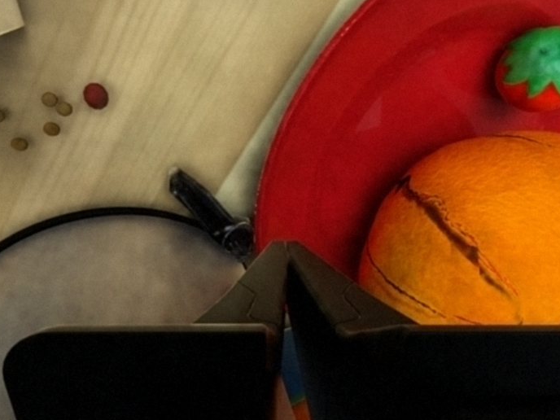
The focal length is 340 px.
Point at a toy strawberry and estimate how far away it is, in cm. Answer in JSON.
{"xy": [557, 54], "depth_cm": 16.3}
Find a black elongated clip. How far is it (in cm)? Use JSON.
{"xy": [239, 240], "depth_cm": 18.8}
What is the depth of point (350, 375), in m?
0.053
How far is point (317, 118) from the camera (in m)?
0.154
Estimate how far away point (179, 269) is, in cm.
14.4
